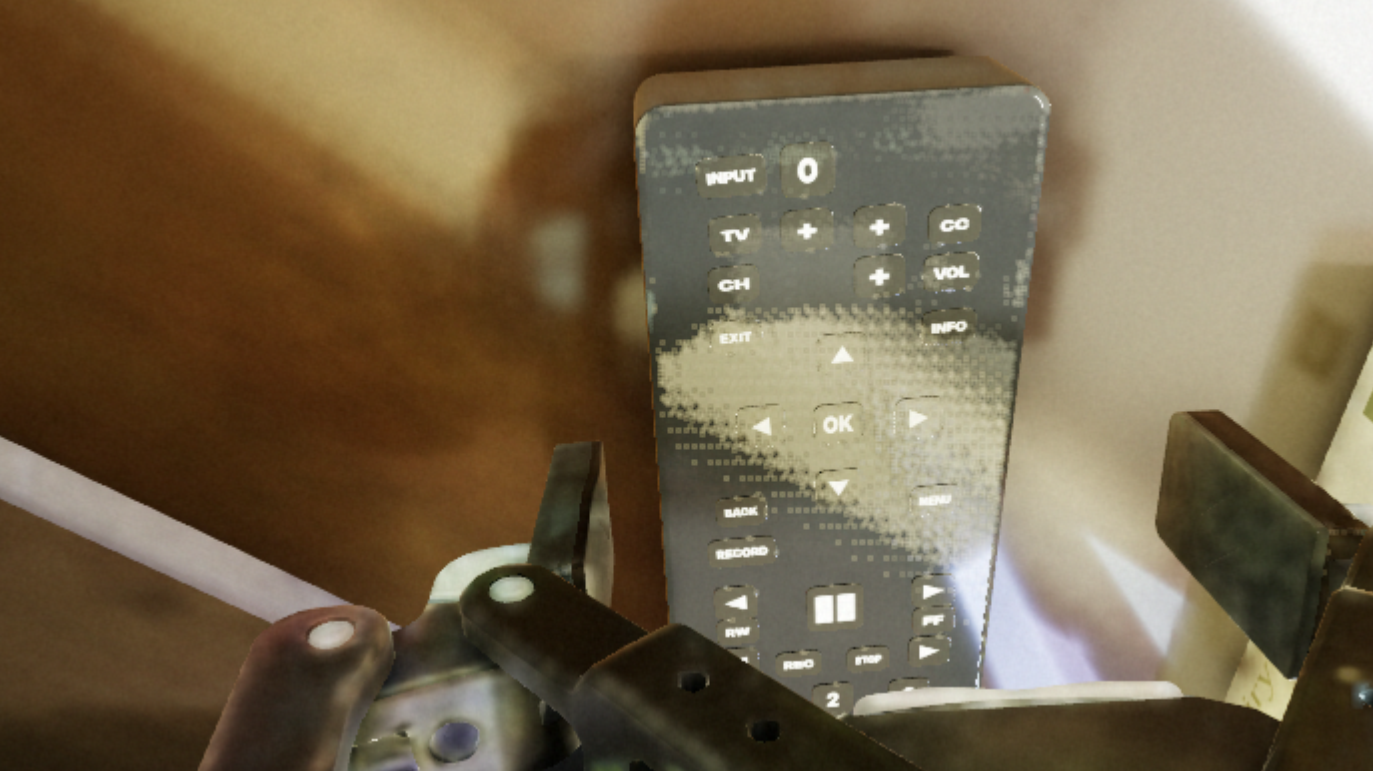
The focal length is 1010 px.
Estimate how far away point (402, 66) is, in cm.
15.5
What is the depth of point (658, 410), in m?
0.15
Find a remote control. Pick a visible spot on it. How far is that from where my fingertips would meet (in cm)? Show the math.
Where the fingertips would meet: pixel (869, 450), depth: about 16.9 cm
Remote control: pixel (910, 246), depth: about 14.4 cm
Forward = object depth - fingertip depth = 14.4 - 16.9 = -2.5 cm
Right of the fingertips: about 0.1 cm
Down from the fingertips: about -3.1 cm
Distance = sqrt(forward^2 + right^2 + down^2) = sqrt((-2.5)^2 + 0.1^2 + (-3.1)^2) = 4.0 cm
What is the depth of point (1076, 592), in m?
0.21
